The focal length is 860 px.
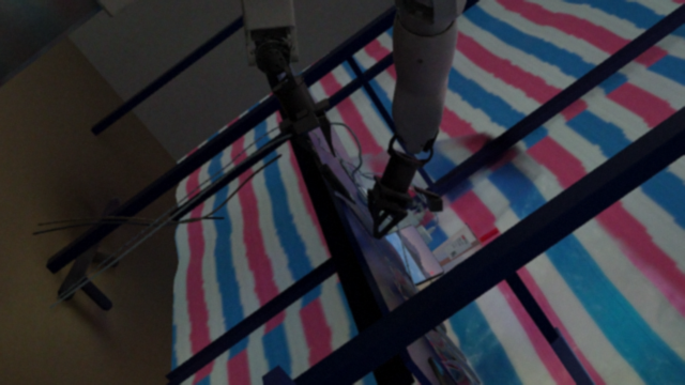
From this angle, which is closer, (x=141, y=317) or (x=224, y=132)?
(x=224, y=132)

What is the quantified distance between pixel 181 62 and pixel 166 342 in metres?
1.122

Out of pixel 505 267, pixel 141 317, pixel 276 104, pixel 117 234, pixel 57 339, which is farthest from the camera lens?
pixel 117 234

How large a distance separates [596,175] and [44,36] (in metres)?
0.836

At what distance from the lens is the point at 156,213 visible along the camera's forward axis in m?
3.301

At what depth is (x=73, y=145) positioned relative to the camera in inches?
115.96

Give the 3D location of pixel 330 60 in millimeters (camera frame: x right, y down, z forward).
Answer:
(-30, -323, 2106)

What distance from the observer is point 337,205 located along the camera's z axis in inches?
63.29

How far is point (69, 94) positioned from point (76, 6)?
6.797 ft

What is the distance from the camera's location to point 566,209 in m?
1.035

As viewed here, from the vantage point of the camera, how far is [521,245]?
3.404ft

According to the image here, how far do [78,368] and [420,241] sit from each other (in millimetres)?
843

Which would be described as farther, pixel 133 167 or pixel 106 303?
pixel 133 167

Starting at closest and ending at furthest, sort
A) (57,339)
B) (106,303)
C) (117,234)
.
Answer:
(57,339) < (106,303) < (117,234)

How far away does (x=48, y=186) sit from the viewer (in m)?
2.528

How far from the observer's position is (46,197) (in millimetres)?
2464

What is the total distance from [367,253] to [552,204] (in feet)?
1.546

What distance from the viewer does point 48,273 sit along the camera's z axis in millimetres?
2171

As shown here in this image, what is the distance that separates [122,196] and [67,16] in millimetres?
1822

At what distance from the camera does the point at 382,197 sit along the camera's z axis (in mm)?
1626

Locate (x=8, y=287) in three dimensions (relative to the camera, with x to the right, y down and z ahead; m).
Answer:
(-0.756, 0.214, 1.948)

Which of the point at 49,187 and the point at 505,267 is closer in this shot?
the point at 505,267

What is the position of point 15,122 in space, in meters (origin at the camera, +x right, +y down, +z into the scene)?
(-0.993, -0.213, 2.617)
